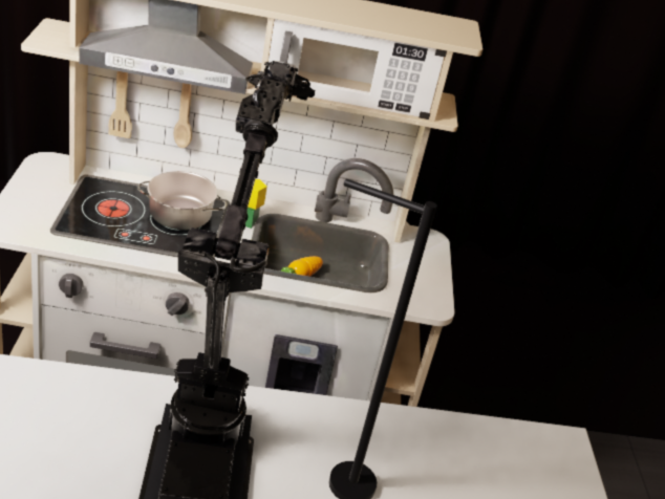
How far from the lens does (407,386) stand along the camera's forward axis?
1.638m

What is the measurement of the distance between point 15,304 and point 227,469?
0.603 metres

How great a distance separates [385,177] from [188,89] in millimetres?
376

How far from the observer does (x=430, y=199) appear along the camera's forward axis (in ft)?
8.394

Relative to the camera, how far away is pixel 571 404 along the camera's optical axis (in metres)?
2.222

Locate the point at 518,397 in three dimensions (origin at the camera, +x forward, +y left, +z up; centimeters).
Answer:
(220.7, -45.0, -35.8)

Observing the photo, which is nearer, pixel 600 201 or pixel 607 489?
pixel 607 489

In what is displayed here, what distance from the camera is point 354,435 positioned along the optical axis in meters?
1.417

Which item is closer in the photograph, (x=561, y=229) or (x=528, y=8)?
(x=528, y=8)

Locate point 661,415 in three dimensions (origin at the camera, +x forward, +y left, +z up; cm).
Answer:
(224.6, -80.5, -40.7)

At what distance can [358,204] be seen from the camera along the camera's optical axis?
170.3 centimetres

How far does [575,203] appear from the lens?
8.365 ft

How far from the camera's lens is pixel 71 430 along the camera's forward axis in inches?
52.26

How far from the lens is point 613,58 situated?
233.2 cm

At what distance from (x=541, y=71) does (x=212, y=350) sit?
147.7cm

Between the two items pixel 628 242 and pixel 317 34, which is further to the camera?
pixel 628 242

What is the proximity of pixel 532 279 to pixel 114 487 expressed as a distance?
1638mm
